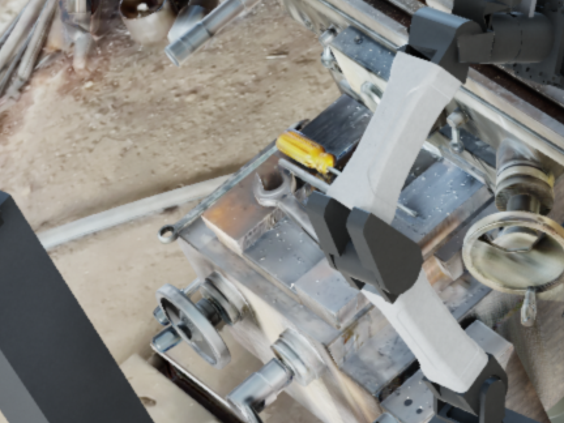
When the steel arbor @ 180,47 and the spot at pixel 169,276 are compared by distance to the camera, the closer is the steel arbor @ 180,47.
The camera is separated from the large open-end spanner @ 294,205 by 14.5 ft.
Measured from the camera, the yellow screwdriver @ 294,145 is 14.8 ft away.
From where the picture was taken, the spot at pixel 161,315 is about 15.6 ft away.
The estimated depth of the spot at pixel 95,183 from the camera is 19.7 ft.
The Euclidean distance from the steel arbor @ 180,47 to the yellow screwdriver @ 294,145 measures 1.3 ft.
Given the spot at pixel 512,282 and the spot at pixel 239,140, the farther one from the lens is the spot at pixel 239,140.
